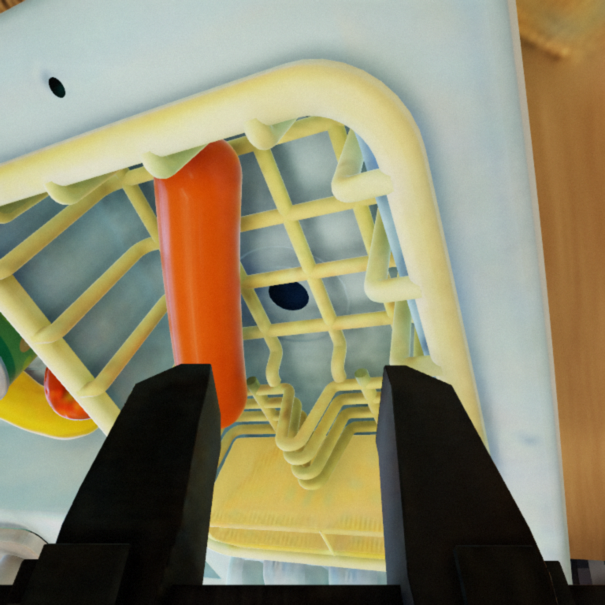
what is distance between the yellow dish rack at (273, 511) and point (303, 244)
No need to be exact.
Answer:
about 11 cm
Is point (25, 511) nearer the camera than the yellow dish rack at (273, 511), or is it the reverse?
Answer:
the yellow dish rack at (273, 511)
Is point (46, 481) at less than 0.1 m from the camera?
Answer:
no
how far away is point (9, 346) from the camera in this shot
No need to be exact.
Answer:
about 19 cm
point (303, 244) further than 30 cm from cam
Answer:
no
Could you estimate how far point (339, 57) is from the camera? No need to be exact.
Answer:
about 9 cm
